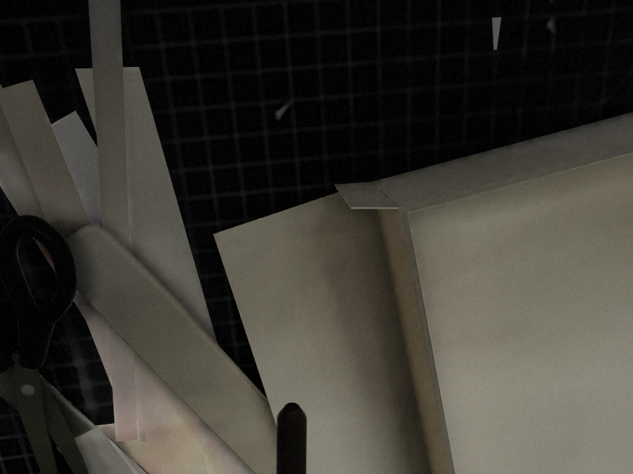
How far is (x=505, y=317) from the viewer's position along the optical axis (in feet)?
0.666

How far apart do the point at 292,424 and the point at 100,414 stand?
14.8cm

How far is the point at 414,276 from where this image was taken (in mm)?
154

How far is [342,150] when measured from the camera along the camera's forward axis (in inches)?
6.96

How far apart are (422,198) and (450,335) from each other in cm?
7.7

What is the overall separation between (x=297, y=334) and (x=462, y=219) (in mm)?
75

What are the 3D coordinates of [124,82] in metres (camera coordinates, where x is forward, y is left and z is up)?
(0.161, 0.062, 0.050)

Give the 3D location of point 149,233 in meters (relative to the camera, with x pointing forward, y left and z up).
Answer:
(0.177, 0.059, 0.001)

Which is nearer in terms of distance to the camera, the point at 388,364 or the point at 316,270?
the point at 316,270

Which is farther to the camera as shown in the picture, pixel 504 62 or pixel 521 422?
pixel 521 422

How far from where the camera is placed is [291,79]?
16.8 centimetres

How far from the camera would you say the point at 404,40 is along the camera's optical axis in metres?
0.168

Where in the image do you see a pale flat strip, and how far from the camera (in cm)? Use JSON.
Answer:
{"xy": [249, 424], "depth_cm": 19.9}

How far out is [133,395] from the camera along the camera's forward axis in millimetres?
194

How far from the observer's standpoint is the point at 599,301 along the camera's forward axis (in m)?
0.206

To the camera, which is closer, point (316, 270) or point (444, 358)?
point (316, 270)

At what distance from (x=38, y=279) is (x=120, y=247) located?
35mm

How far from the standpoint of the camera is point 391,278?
0.193 meters
